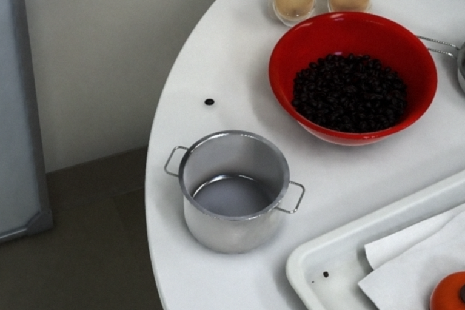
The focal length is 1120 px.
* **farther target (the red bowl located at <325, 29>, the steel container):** red bowl
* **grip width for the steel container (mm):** 103
